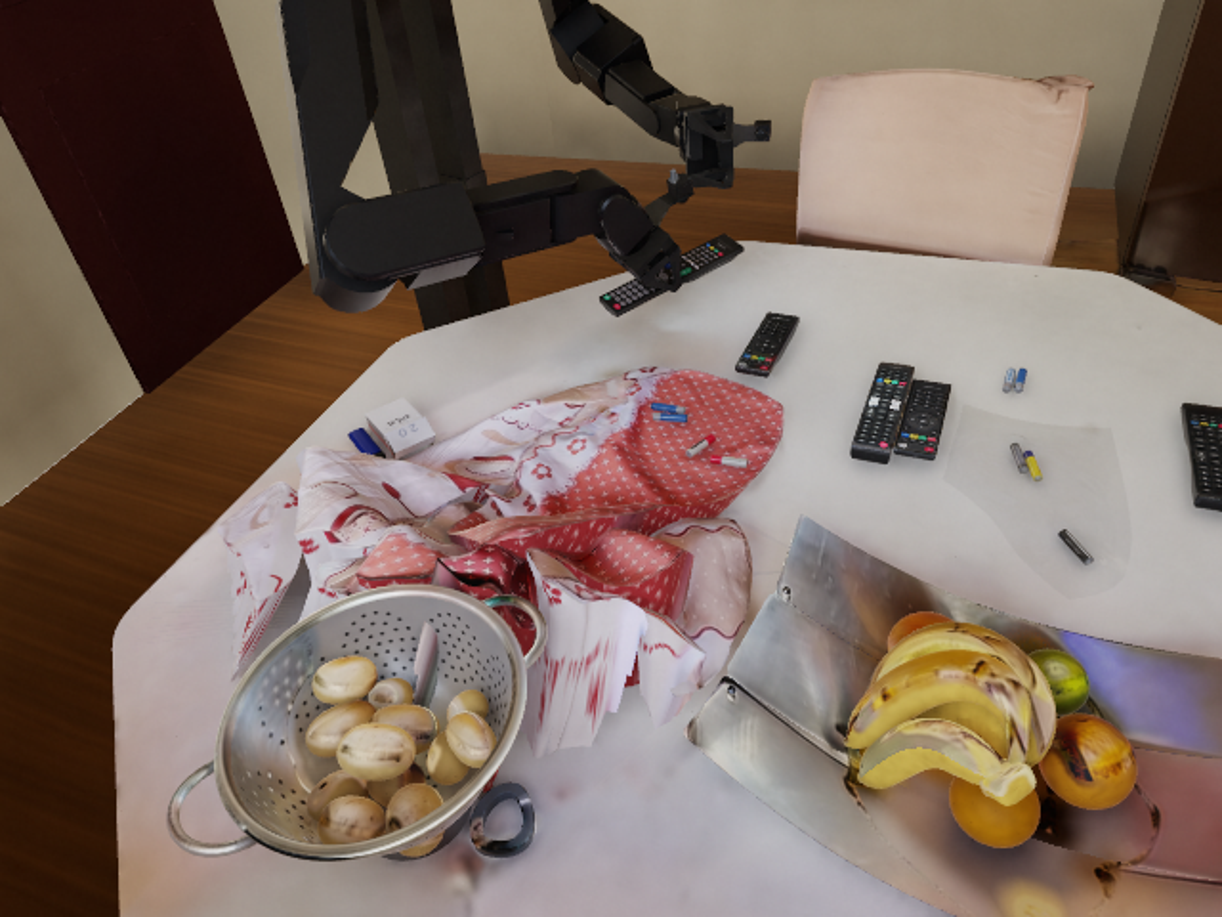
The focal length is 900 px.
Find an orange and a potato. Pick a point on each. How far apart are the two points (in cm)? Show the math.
Orange: pixel (1087, 770), depth ≈ 65.6 cm
Potato: pixel (359, 753), depth ≈ 67.7 cm
Offset in the image plane ≈ 53.5 cm
Depth offset = 67.7 - 65.6 = 2.1 cm
Total distance = √(offset in the image plane² + depth offset²) = √(53.5² + 2.1²) = 53.5 cm
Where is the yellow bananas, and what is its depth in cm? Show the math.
Position in the image: (927, 679)
Edge pixels: (945, 771), (964, 623)
Size in pixels = √((964 - 945)² + (771 - 623)²) = 149 px
True size ≈ 11.9 cm
Depth = focal length · true size / size in pixels = 900 · 11.9 / 149 = 71.9 cm
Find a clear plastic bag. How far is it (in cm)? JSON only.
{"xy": [1018, 469], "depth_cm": 99.4}
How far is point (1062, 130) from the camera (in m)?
1.26
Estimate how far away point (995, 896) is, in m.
0.64
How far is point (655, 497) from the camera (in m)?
1.01
